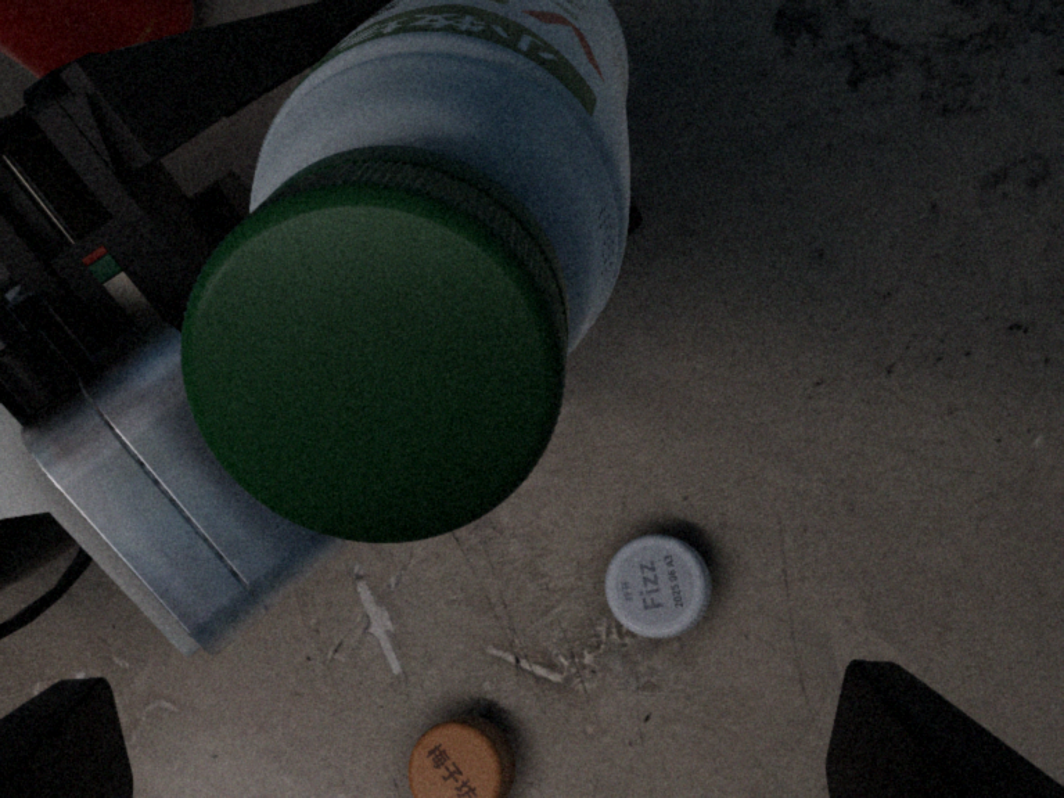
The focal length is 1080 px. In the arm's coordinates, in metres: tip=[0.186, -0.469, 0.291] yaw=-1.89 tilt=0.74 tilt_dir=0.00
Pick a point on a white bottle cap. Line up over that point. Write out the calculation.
White bottle cap: at (647, 592)
Spot straight below the gripper: (712, 652)
Gap right in the picture ≈ -0.017 m
Gap up in the picture ≈ 0.017 m
Picture right, in the arm's axes = (cos(yaw), sin(yaw)) = (cos(-1.89), sin(-1.89)) = (-0.314, -0.949)
Picture up, in the arm's axes = (-sin(yaw), cos(yaw)) = (0.949, -0.314)
Move = gap right × picture right + gap up × picture up = -0.017 × (-0.314, -0.949) + 0.017 × (0.949, -0.314) = (0.021, 0.011) m
Target = tip + move = (0.186, -0.469) + (0.021, 0.011) = (0.207, -0.458) m
Length of the move = √(0.021² + 0.011²) = 0.024 m
Lined up already (within 0.02 m)? 0.024 ≥ 0.02, so no
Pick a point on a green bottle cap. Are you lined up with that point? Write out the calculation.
Green bottle cap: at (344, 414)
Spot straight below the gripper: (712, 652)
Gap right in the picture ≈ -0.016 m
Gap up in the picture ≈ 0.029 m
Picture right, in the arm's axes = (cos(yaw), sin(yaw)) = (cos(-1.89), sin(-1.89)) = (-0.314, -0.949)
Picture up, in the arm's axes = (-sin(yaw), cos(yaw)) = (0.949, -0.314)
Move = gap right × picture right + gap up × picture up = -0.016 × (-0.314, -0.949) + 0.029 × (0.949, -0.314) = (0.033, 0.006) m
Target = tip + move = (0.186, -0.469) + (0.033, 0.006) = (0.219, -0.463) m
Length of the move = √(0.033² + 0.006²) = 0.034 m
Lined up (within 0.02 m)? 0.034 ≥ 0.02, so no
